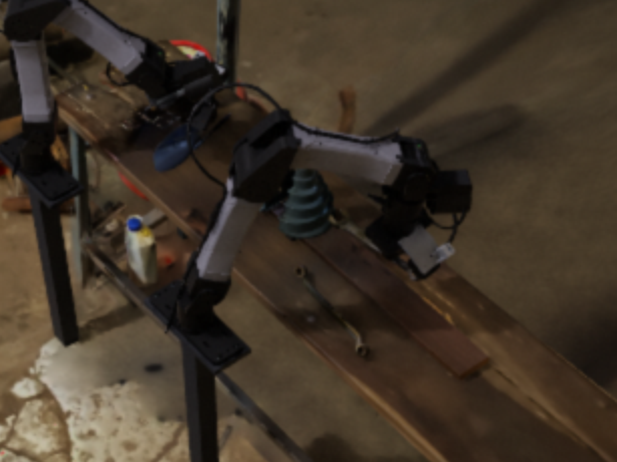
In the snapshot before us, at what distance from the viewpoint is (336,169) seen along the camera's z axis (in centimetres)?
211.2

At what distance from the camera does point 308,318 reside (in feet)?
7.845

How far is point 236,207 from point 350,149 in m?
0.203

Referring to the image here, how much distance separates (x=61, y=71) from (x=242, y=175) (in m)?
1.609

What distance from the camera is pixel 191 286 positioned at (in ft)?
7.376

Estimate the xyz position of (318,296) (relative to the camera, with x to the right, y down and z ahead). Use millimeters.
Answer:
(17, 116, 2405)

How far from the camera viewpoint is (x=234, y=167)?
2136 mm

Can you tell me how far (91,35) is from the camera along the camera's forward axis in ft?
7.785

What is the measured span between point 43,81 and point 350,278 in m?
0.669

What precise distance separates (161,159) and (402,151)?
2.185 feet

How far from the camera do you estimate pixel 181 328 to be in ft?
7.695

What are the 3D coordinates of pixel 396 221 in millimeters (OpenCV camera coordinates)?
(143, -14, 2231)

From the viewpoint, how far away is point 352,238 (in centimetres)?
251.1

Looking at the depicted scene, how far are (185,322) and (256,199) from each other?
0.328 m

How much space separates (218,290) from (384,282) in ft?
1.112

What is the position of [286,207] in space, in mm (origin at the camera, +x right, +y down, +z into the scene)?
(-42, -43, 2491)

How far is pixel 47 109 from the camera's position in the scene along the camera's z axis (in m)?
2.490

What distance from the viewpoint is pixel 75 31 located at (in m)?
2.365
